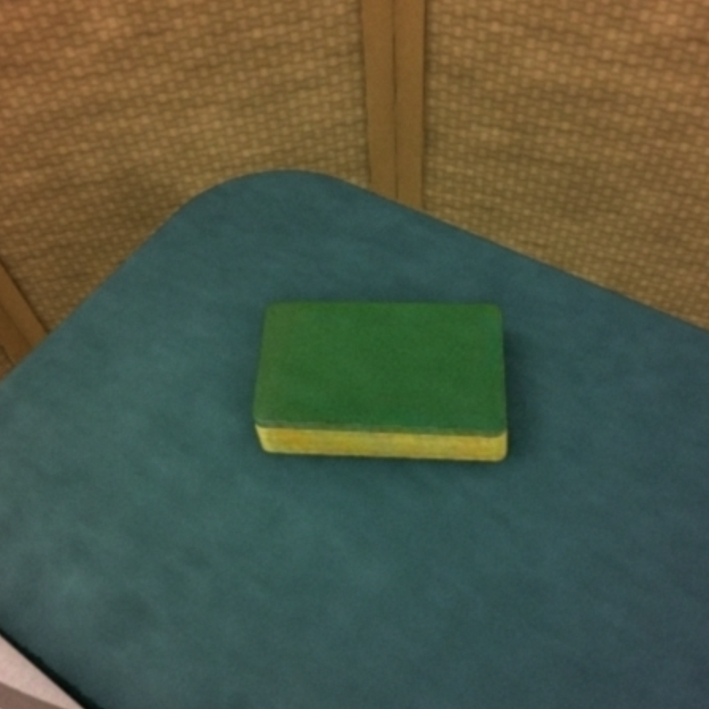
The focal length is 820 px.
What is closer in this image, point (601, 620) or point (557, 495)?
point (601, 620)

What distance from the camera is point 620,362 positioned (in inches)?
15.00

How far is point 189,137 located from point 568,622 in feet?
2.114

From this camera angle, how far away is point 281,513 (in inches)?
13.76

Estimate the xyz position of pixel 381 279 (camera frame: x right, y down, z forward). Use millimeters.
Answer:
(14, -38, 415)

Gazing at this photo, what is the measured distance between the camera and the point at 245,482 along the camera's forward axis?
358mm

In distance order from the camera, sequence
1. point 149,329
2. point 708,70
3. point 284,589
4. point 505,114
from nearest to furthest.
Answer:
point 284,589 < point 149,329 < point 708,70 < point 505,114

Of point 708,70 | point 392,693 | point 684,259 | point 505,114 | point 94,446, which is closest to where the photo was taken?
point 392,693

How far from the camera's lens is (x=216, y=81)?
771mm

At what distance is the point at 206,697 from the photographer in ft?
1.019

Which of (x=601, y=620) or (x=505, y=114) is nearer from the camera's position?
(x=601, y=620)

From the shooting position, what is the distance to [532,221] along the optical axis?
90.3 cm

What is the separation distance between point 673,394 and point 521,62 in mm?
467

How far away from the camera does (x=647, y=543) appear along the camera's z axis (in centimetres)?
33.4

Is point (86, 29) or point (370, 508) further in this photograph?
point (86, 29)

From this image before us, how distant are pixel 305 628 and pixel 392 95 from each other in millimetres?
613

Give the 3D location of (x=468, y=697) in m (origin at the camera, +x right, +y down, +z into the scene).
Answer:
(0.043, 0.128, 0.306)

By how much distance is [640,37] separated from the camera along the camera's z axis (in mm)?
686

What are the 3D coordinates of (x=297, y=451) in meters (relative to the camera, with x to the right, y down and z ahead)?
(-0.025, 0.043, 0.362)

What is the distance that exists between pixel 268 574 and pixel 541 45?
566 mm

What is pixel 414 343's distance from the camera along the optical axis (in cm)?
35.8

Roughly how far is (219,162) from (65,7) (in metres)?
0.215

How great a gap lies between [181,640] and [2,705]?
67mm
